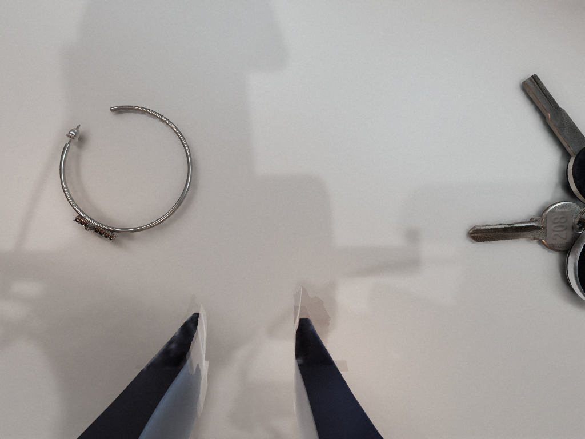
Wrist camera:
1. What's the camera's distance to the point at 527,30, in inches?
6
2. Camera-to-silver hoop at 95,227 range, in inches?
6
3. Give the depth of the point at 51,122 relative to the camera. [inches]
6
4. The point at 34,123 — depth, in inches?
6
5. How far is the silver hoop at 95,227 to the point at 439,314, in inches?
6
